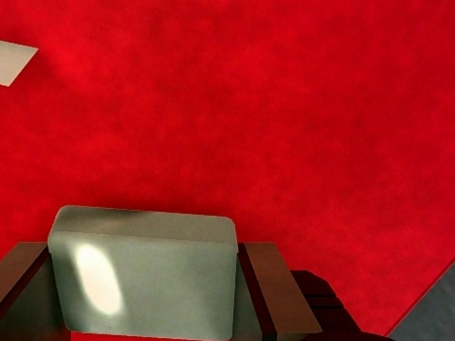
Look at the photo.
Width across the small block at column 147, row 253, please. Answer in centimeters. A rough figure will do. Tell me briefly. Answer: To grasp the small block at column 147, row 253, the gripper must open about 3cm.
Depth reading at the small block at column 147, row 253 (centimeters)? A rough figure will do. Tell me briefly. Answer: Measured from the camera, the small block at column 147, row 253 is 9cm away.
